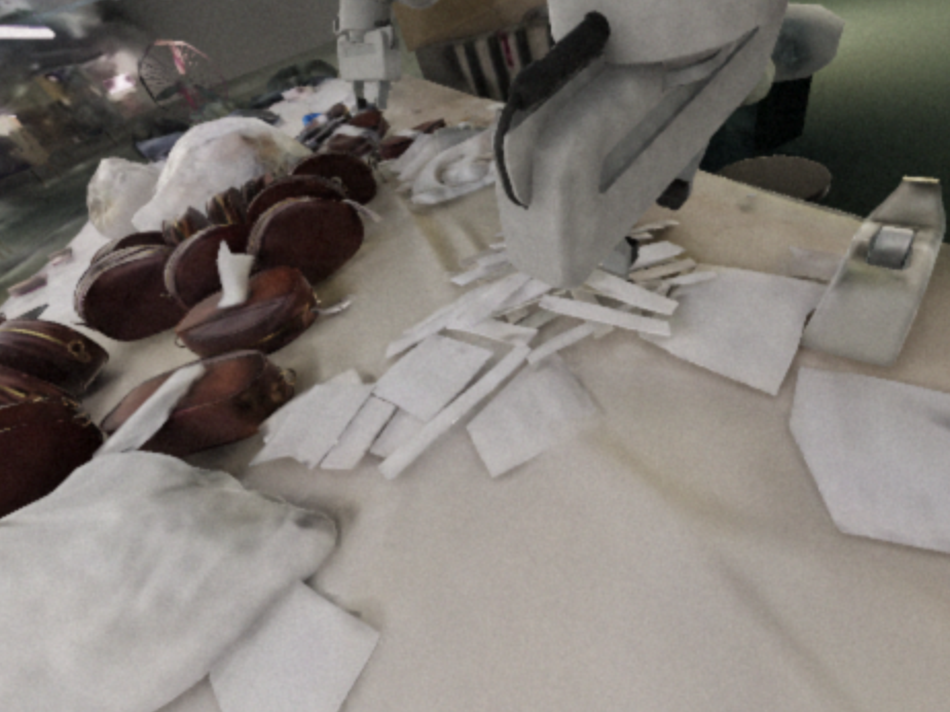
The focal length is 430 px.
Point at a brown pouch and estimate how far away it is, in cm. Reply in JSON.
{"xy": [190, 416], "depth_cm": 56.0}
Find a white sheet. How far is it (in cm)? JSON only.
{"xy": [299, 669], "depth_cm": 36.4}
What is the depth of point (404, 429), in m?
0.54
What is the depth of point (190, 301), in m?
0.81
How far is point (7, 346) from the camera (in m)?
0.73
